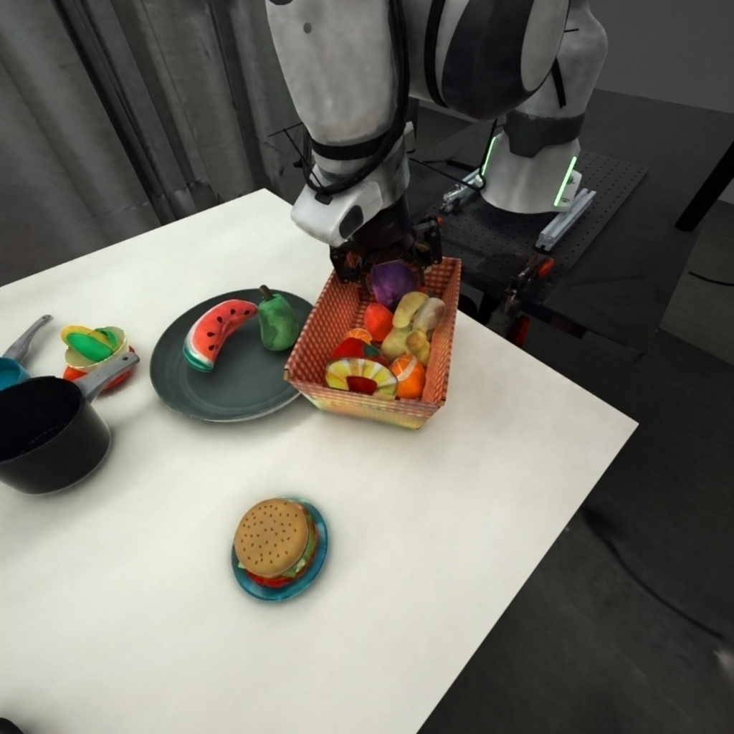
In the depth comparison of the toy hamburger at <274, 537> and the melon at <223, 322>, the closer one is the toy hamburger.
The depth of the surface at <638, 505> minus the depth of the surface at <351, 600> comes out to 786 mm.
The distance between the lens and the black pot at <39, 451> is 358 mm.
Along the camera's viewing axis, the surface at <173, 612> is 341 mm out.
In terms of distance to the camera, between the surface at <547, 338> and the surface at <680, 438> the larger belongs to the surface at <547, 338>.
Straight-line distance, the toy hamburger at <274, 537> to the surface at <638, 505>: 1282 mm.
